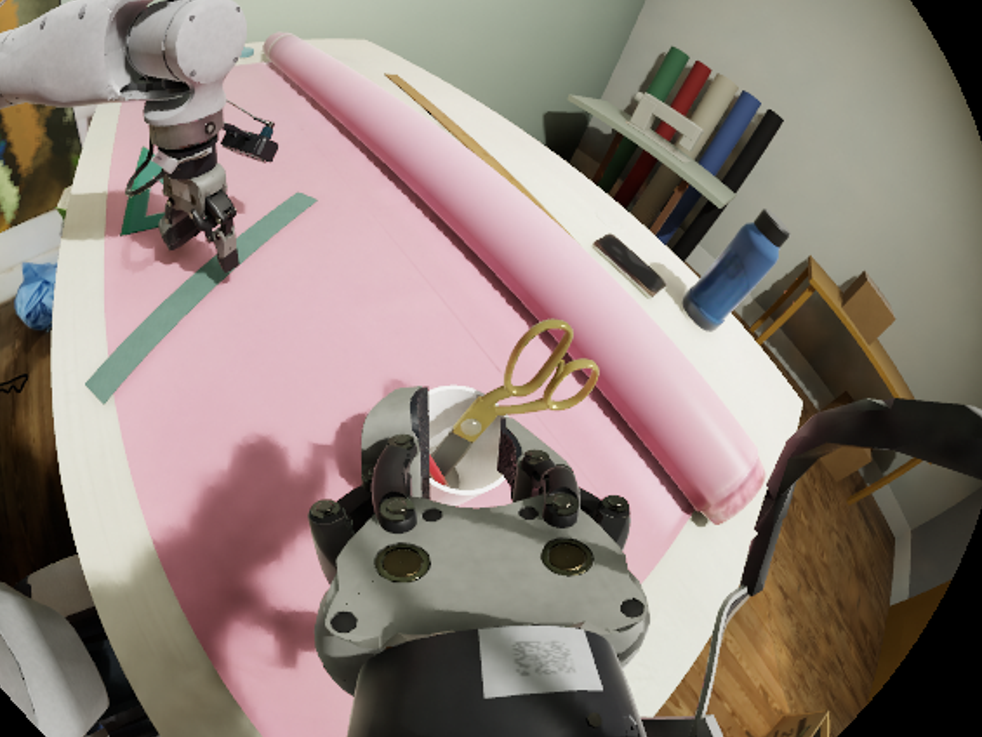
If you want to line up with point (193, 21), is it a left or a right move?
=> left
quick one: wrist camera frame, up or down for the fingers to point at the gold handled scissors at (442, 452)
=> down
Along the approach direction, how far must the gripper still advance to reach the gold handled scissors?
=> approx. 102 millimetres
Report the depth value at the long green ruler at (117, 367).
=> approx. 317 millimetres
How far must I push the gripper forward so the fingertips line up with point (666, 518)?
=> approx. 140 millimetres
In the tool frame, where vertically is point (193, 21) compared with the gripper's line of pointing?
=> up 260 millimetres
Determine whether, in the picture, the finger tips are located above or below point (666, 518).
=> above
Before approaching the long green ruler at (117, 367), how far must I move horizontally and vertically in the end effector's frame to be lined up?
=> left 353 millimetres, then down 29 millimetres
